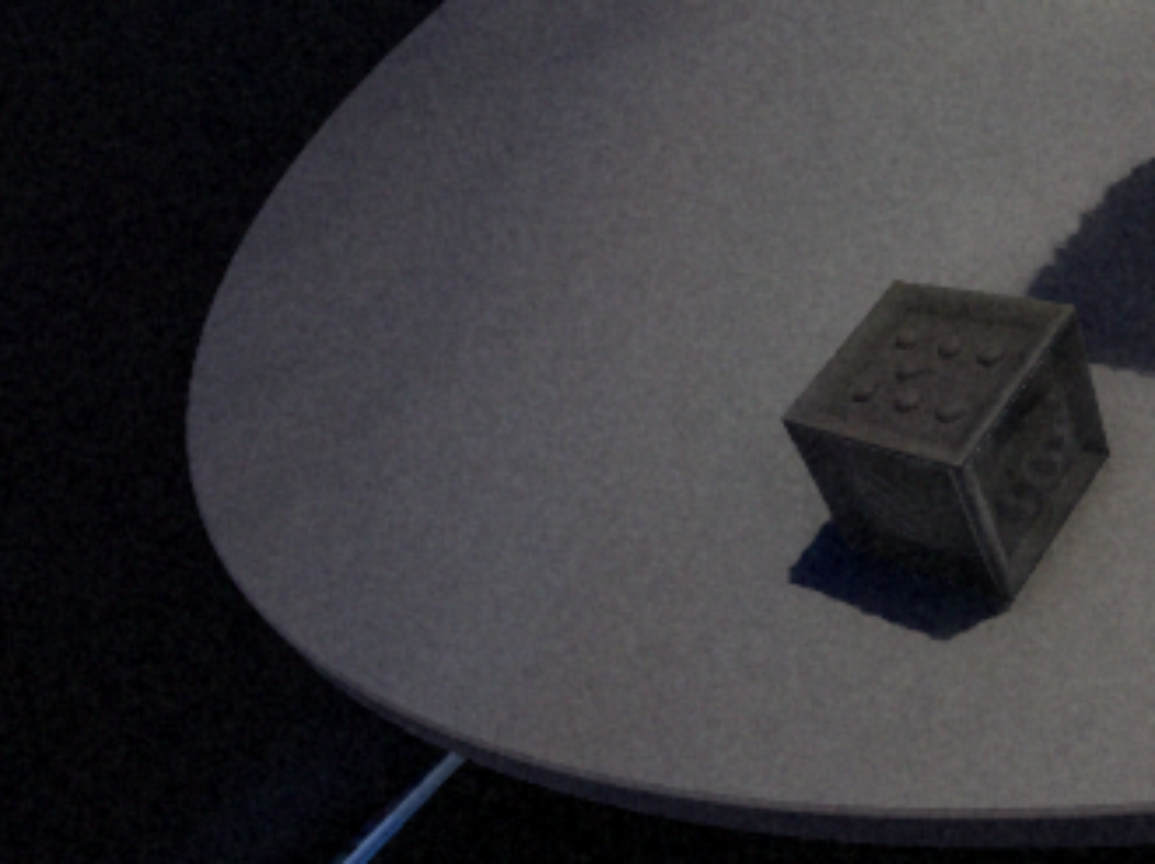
Query: From this photo, how wide is the gray block?
(A) 2 centimeters
(B) 7 centimeters
(C) 1 centimeter
(D) 4 centimeters
Result: (B) 7 centimeters
Query: Give me the range from the camera to the gray block.
(A) 26 centimeters
(B) 13 centimeters
Result: (A) 26 centimeters
